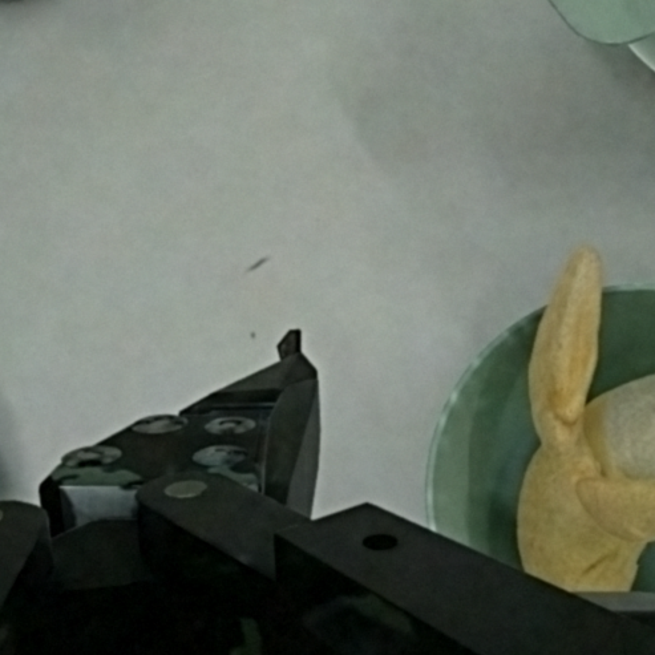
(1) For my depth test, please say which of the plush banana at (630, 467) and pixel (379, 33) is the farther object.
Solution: It's pixel (379, 33).
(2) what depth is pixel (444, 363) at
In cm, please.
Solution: The depth is 42.7 centimeters.
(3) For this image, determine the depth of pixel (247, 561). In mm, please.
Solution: 90 millimeters.
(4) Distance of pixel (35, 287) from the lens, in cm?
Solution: Maybe 49.4 centimeters.
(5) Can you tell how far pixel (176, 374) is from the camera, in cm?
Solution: 45.9 centimeters from the camera.
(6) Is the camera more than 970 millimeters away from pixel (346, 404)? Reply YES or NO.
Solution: NO
